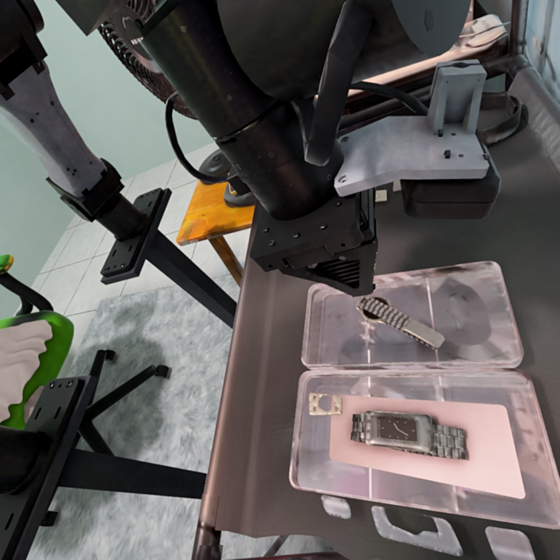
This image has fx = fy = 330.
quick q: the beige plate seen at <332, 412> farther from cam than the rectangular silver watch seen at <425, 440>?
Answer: yes
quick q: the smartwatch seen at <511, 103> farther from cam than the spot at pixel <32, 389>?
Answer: no
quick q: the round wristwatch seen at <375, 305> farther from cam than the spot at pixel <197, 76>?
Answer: yes
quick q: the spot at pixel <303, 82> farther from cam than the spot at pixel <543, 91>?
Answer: no
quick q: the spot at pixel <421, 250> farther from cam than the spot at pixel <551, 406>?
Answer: yes
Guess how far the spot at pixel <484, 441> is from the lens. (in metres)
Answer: 0.228 meters
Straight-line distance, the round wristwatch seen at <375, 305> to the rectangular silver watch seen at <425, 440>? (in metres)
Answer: 0.120 meters
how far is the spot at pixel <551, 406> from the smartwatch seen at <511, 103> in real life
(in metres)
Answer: 0.324 meters
